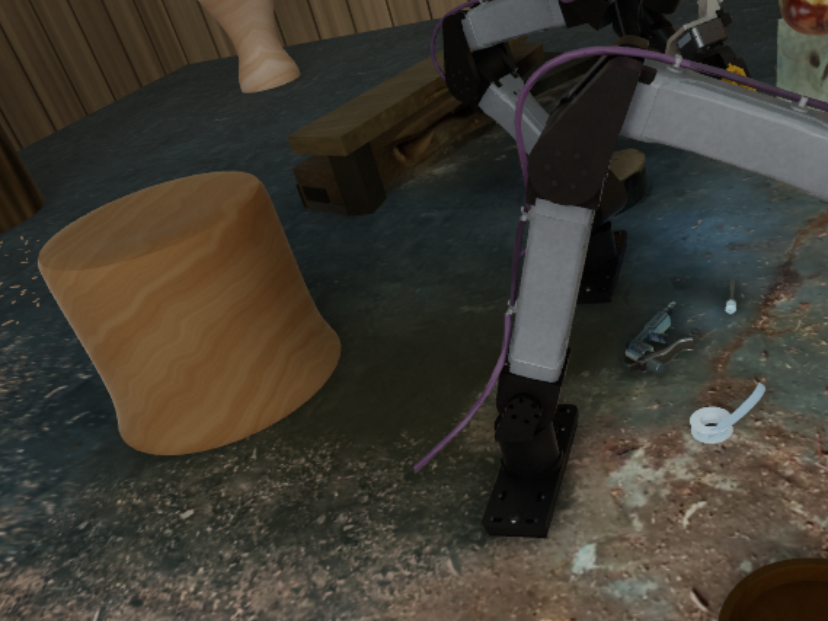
Operator: What's the actual width across the wooden stump?
1: 0.65 m
2: 0.30 m
Robot: 2
Operator: distance camera the wooden stump
1: 1.02 m
2: 1.48 m
3: 2.16 m
Robot: 1
